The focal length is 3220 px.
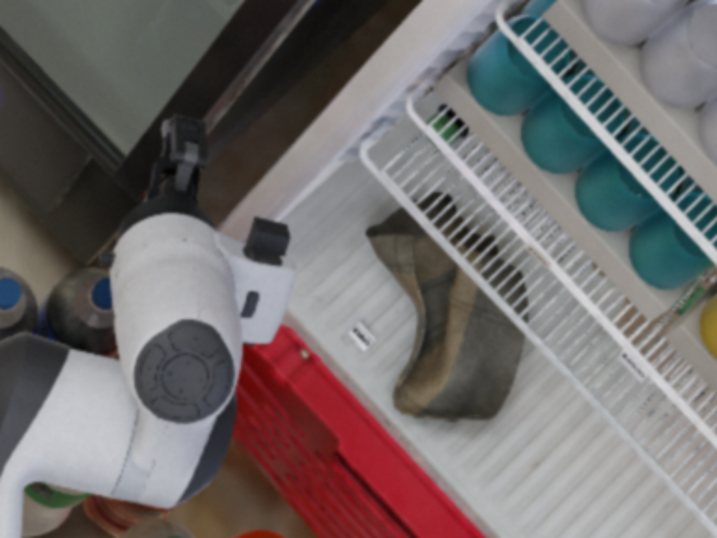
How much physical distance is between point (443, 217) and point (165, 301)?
3.350ft

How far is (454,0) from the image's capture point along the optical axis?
8.194 feet

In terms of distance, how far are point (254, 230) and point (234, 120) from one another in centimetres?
93.7

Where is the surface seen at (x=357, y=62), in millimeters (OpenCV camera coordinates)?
(-1, -239, 3736)

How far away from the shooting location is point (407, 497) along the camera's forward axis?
125.60 inches

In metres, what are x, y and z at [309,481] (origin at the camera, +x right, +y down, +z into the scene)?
(-0.051, 0.219, 3.331)

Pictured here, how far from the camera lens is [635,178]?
102.98 inches

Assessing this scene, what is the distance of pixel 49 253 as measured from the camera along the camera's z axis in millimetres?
3570

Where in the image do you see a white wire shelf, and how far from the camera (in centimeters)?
(590, 396), 283.7 centimeters

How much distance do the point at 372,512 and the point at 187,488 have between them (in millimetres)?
1029

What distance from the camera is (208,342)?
2178mm

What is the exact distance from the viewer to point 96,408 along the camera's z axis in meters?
2.228

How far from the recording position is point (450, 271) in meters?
3.185

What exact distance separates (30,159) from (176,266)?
3.635ft

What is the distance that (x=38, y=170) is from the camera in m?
3.326

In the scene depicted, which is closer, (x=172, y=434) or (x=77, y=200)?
(x=172, y=434)
